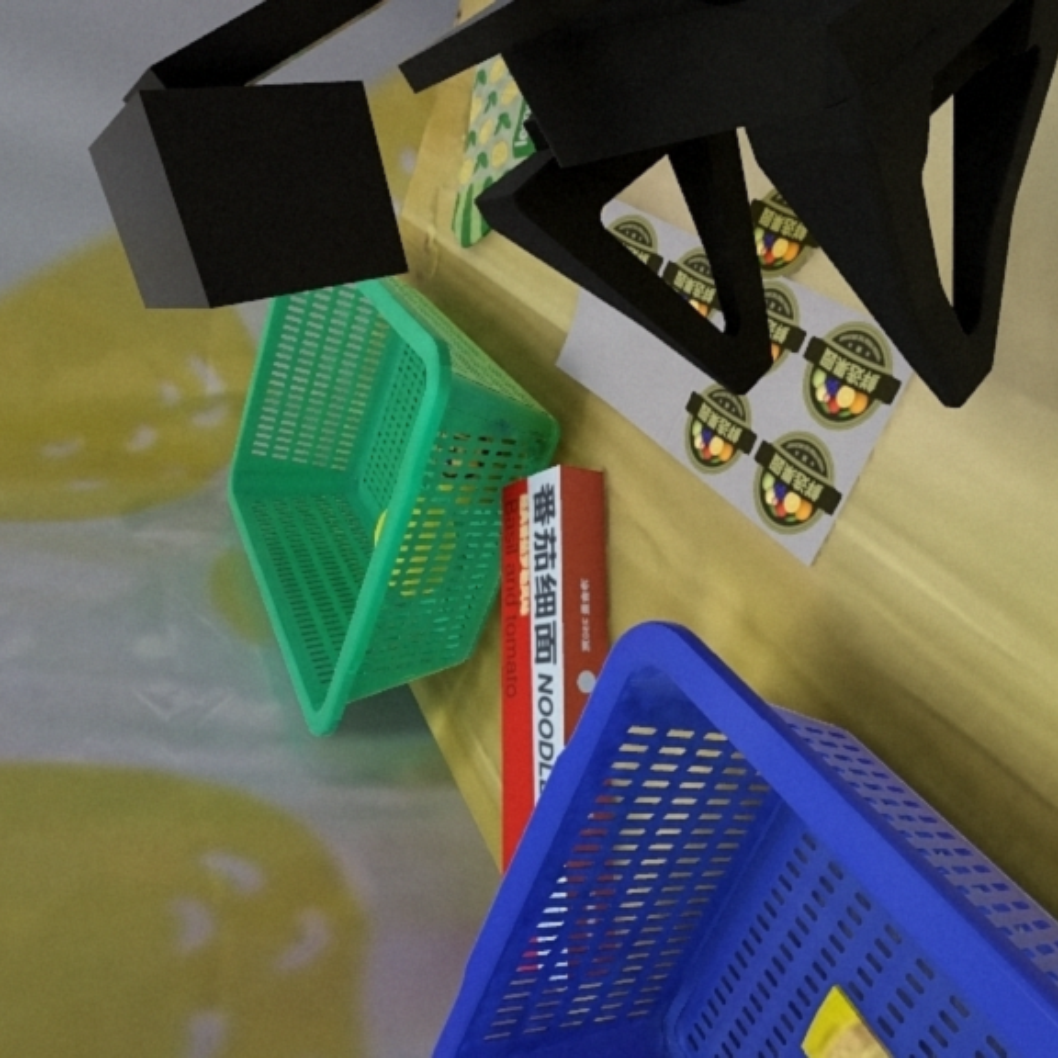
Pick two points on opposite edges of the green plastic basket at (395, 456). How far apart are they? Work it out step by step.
True size ≈ 31.4 cm
Edge pixels: (324, 736), (431, 301)
Size in the image = sqrt((431 - 324)^2 + (736 - 301)^2) = 448 px
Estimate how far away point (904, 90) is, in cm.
11.2
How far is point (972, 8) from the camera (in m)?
0.12
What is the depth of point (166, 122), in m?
0.09
